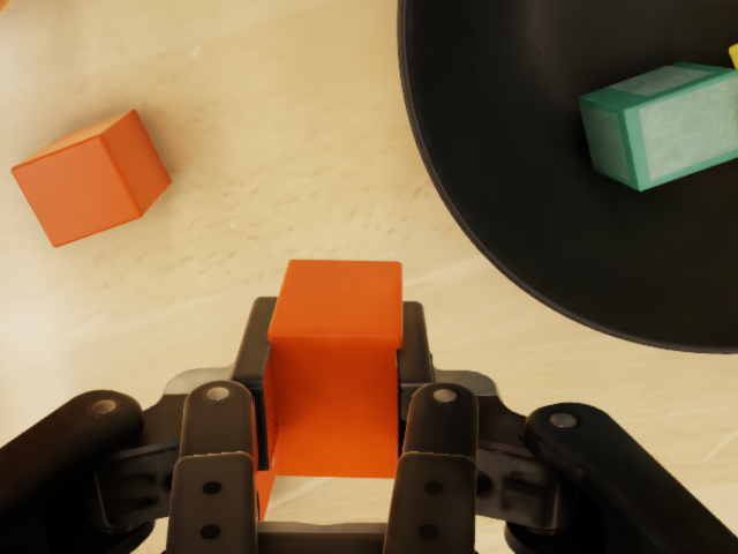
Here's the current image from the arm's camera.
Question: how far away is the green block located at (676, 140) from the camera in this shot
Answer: Depth: 226 mm.

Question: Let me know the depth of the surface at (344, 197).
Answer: Somewhere near 284 mm.

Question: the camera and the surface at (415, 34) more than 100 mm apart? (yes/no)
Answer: yes

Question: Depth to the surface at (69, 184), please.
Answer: It's roughly 254 mm from the lens.

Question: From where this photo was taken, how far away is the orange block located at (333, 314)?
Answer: It's roughly 175 mm from the lens.

